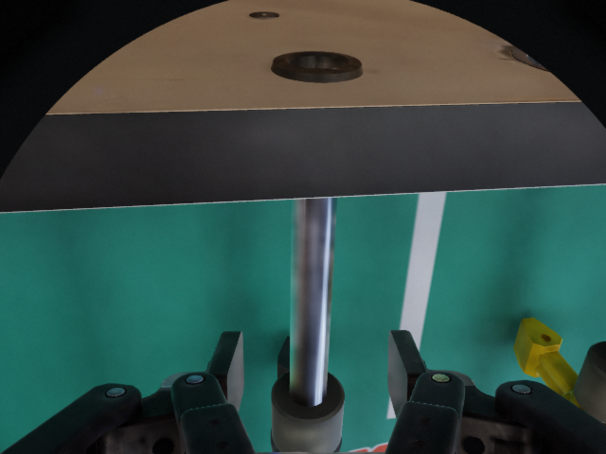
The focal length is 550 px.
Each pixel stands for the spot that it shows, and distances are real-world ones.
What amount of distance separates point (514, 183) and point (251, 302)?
0.591ft

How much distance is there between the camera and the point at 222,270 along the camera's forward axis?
288 mm

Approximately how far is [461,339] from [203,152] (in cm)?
25.3

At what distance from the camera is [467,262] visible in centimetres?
30.8

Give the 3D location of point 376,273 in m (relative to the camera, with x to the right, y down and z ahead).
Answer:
(0.041, 0.026, 0.304)

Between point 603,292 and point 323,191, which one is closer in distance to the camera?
point 323,191

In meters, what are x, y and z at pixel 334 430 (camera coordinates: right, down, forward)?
(0.013, 0.086, 0.231)

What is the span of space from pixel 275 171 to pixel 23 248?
0.589 ft

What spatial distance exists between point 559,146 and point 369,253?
0.506 ft

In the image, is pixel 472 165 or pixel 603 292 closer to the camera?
pixel 472 165

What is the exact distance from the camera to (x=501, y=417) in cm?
13.1

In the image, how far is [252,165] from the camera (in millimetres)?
141

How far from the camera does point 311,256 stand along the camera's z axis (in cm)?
18.9

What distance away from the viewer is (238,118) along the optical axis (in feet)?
0.440

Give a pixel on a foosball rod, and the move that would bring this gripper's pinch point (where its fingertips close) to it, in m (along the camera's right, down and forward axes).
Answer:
[319, 408], offset (0.002, 0.032, 0.039)

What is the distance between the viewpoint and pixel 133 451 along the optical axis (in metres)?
0.132

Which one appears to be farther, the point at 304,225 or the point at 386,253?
the point at 386,253

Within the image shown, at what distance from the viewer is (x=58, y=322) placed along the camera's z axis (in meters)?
0.291
